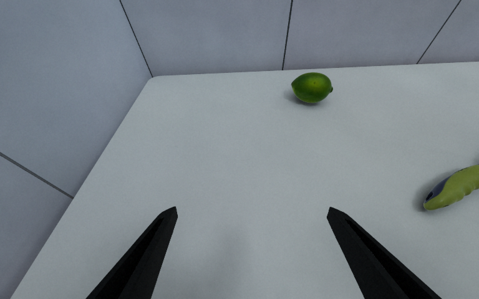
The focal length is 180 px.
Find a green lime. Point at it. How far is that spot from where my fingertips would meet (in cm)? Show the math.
Where the fingertips would meet: at (252, 214), depth ~ 11.2 cm
Green lime: at (317, 91), depth ~ 38.5 cm
Forward = object depth - fingertip depth = 38.5 - 11.2 = 27.3 cm
Right of the fingertips ~ 15.8 cm
Down from the fingertips ~ -16.4 cm
Total distance = sqrt(forward**2 + right**2 + down**2) = sqrt(27.3**2 + 15.8**2 + (-16.4)**2) = 35.6 cm
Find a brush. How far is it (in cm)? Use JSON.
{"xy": [453, 194], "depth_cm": 23.6}
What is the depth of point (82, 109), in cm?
32.0
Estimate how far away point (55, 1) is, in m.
0.276
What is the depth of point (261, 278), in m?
0.210
